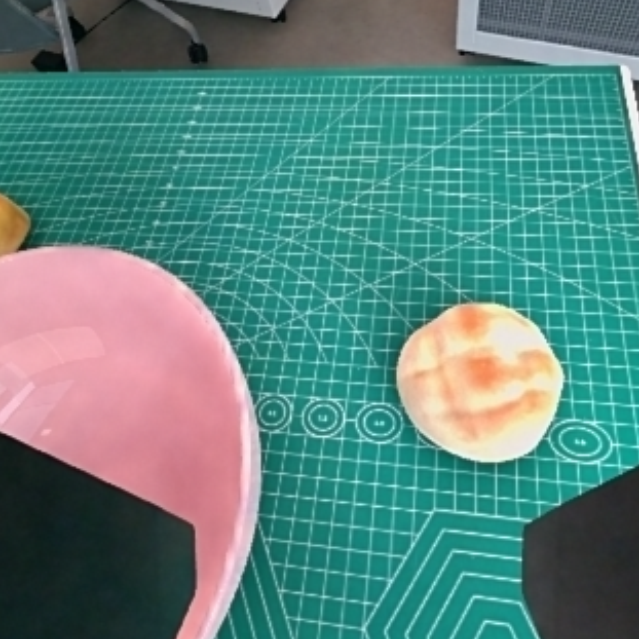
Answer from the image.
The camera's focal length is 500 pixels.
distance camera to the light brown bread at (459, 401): 23.3 cm.
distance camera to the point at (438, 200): 32.0 cm.
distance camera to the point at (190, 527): 8.7 cm.
